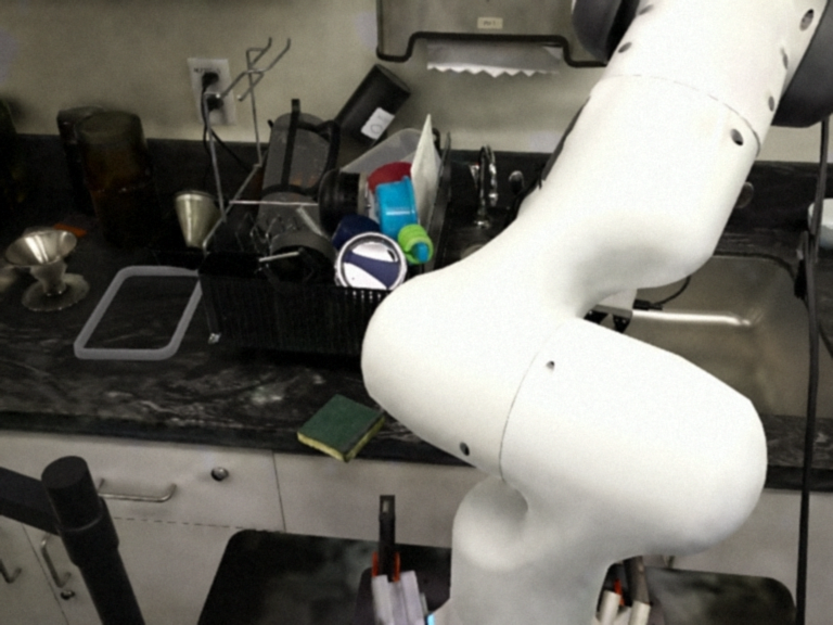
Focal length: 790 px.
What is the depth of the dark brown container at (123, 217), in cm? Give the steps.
Real span ≈ 10.2 cm
Opposite edges: (98, 223), (161, 209)
Apparent span = √((161 - 98)² + (223 - 209)²) = 65 px
Distance = focal length · real span / apparent span = 790 · 10.2 / 65 = 124.0 cm
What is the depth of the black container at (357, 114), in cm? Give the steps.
Real span ≈ 7.3 cm
Opposite edges: (344, 105), (381, 133)
Apparent span = √((381 - 344)² + (133 - 105)²) = 46 px
Distance = focal length · real span / apparent span = 790 · 7.3 / 46 = 125.4 cm
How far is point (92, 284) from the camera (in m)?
1.240
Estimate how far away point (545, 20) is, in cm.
104.7
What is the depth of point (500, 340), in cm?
45.2
